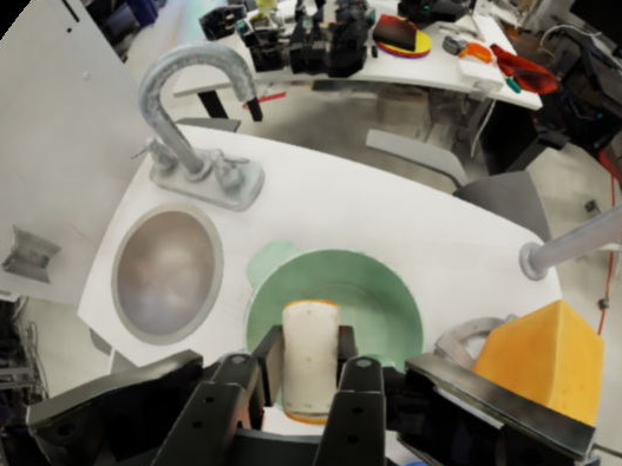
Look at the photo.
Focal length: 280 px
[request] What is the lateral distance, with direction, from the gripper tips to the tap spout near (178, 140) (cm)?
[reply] Left by 13.8 cm.
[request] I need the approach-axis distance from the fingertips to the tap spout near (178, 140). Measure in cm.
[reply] 10.6 cm.
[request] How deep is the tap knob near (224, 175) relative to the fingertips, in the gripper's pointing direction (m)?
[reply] 0.130 m.
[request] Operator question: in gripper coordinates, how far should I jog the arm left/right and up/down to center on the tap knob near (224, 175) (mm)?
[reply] Left by 96 mm, up by 110 mm.
